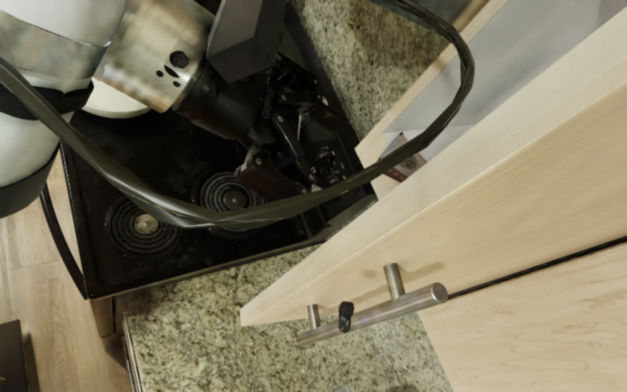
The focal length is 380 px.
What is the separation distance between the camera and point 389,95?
2.939 feet

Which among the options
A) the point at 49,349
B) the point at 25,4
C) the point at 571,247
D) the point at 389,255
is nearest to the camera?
the point at 25,4

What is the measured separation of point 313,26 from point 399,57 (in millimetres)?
370

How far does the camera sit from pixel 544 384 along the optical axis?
0.372 m

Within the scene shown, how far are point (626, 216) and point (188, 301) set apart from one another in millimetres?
910

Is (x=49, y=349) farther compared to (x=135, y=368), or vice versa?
(x=49, y=349)

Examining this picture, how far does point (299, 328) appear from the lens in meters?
1.034

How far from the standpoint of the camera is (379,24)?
886 mm

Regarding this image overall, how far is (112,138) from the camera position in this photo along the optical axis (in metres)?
0.996

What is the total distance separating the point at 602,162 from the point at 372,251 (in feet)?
0.364

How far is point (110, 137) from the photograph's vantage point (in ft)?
3.266

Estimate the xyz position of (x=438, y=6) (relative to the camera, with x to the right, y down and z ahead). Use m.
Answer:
(0.126, -0.191, 0.379)

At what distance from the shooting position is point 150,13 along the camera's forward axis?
0.242 metres

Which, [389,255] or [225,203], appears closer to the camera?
[389,255]

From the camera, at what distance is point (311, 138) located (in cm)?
101.2

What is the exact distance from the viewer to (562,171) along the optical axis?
0.486 feet

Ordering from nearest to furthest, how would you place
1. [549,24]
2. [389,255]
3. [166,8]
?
[389,255]
[166,8]
[549,24]

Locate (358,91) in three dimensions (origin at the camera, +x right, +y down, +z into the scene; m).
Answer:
(0.119, -0.275, 0.984)

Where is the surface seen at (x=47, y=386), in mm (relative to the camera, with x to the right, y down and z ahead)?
(-995, 714, 1406)

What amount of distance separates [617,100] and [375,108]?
0.860m

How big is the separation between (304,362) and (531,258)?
2.639 feet

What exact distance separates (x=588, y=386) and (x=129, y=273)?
854 mm

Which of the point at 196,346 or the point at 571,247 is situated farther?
the point at 196,346
